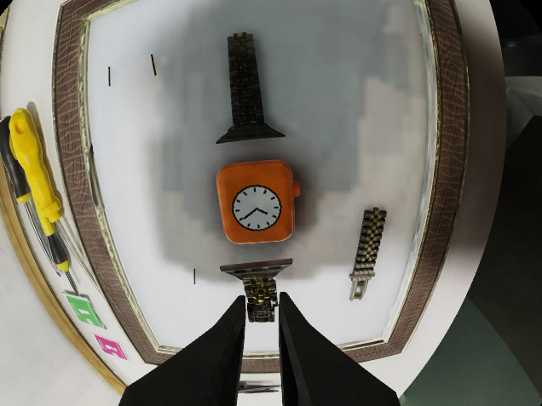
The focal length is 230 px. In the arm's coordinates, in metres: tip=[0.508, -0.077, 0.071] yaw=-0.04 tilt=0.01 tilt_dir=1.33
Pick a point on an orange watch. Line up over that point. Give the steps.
Orange watch: pixel (258, 194)
Spot straight below the gripper: (263, 272)
Error right in the image ≈ -0.003 m
Error up in the image ≈ 0.051 m
Image right, in the arm's axes = (cos(yaw), sin(yaw)) = (cos(-0.04), sin(-0.04)) = (0.999, -0.040)
Image up, in the arm's axes = (-sin(yaw), cos(yaw)) = (0.040, 0.999)
Move = error right * image right + error up * image up = -0.003 * (0.999, -0.040) + 0.051 * (0.040, 0.999) = (-0.001, 0.051) m
New position = tip + move = (0.508, -0.077) + (-0.001, 0.051) = (0.507, -0.026) m
Length of the move = sqrt((-0.001)^2 + 0.051^2) = 0.051 m
Lined up before moving (within 0.02 m)? 0.051 >= 0.02, so no
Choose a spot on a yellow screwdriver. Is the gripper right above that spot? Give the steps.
Yellow screwdriver: pixel (23, 122)
Spot straight below the gripper: (263, 272)
Error right in the image ≈ -0.166 m
Error up in the image ≈ 0.104 m
Image right, in the arm's axes = (cos(yaw), sin(yaw)) = (cos(-0.04), sin(-0.04)) = (0.999, -0.040)
Image up, in the arm's axes = (-sin(yaw), cos(yaw)) = (0.040, 0.999)
Move = error right * image right + error up * image up = -0.166 * (0.999, -0.040) + 0.104 * (0.040, 0.999) = (-0.162, 0.111) m
New position = tip + move = (0.508, -0.077) + (-0.162, 0.111) = (0.346, 0.034) m
Length of the move = sqrt((-0.162)^2 + 0.111^2) = 0.196 m
Lined up (within 0.02 m)? 0.196 >= 0.02, so no
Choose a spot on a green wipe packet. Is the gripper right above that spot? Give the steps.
Green wipe packet: pixel (83, 314)
Spot straight below the gripper: (263, 272)
Error right in the image ≈ -0.180 m
Error up in the image ≈ -0.076 m
Image right, in the arm's axes = (cos(yaw), sin(yaw)) = (cos(-0.04), sin(-0.04)) = (0.999, -0.040)
Image up, in the arm's axes = (-sin(yaw), cos(yaw)) = (0.040, 0.999)
Move = error right * image right + error up * image up = -0.180 * (0.999, -0.040) + (-0.076) * (0.040, 0.999) = (-0.183, -0.069) m
New position = tip + move = (0.508, -0.077) + (-0.183, -0.069) = (0.325, -0.146) m
Length of the move = sqrt((-0.183)^2 + (-0.069)^2) = 0.196 m
Lined up (within 0.02 m)? 0.196 >= 0.02, so no
